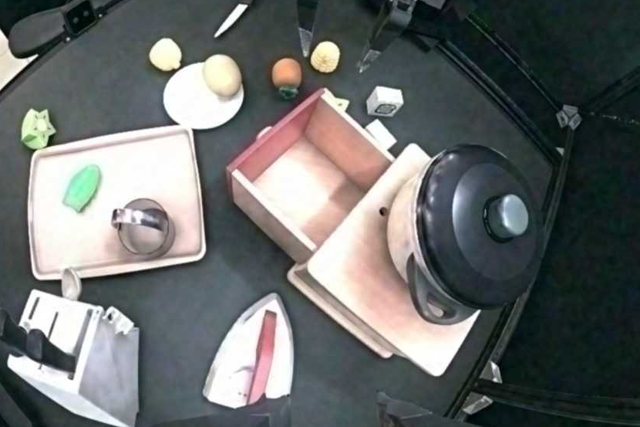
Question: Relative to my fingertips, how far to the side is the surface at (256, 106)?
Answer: Left 11 centimeters.

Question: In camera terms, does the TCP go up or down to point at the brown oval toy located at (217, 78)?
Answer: Up.

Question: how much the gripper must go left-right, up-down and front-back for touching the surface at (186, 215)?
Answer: Left 16 centimeters, then up 6 centimeters, then forward 19 centimeters.

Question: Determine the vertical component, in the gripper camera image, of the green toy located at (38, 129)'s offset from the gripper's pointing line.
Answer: Up 15 centimeters.

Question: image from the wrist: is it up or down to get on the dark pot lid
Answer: Up.

